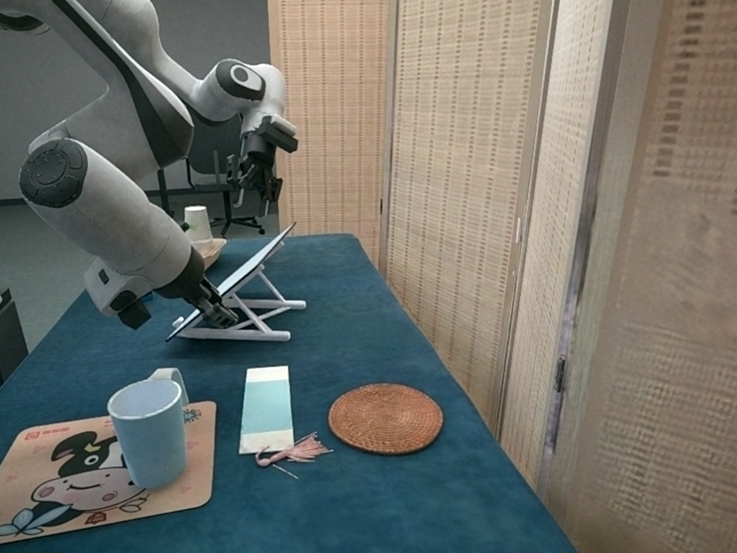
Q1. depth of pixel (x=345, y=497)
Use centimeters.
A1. 55.6 centimetres

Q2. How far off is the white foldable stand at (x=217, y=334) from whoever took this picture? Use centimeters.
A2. 90.4 centimetres

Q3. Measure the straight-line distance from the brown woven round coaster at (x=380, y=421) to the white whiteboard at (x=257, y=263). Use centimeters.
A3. 31.2 centimetres

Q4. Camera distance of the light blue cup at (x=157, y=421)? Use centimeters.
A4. 52.9 centimetres

